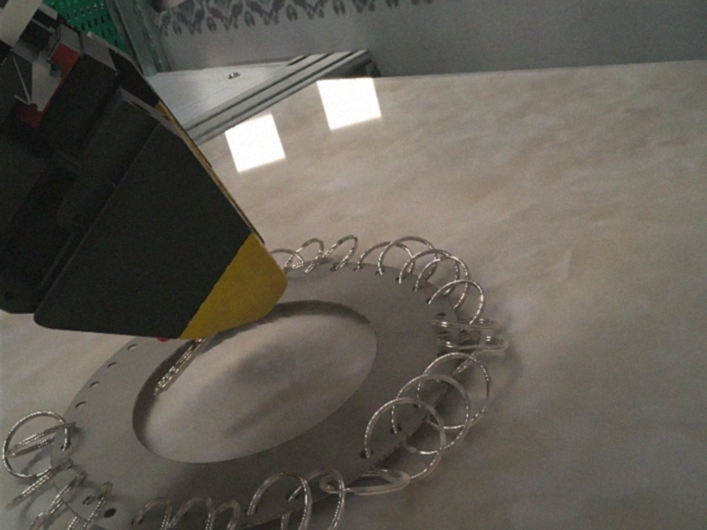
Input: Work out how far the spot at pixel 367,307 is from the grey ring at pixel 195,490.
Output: 9.1 cm
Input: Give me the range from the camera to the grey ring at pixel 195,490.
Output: 21.7 cm
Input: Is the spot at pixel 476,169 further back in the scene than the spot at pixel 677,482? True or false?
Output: true
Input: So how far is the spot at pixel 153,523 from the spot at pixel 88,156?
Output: 9.8 cm
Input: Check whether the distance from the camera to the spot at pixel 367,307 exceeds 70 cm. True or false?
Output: false
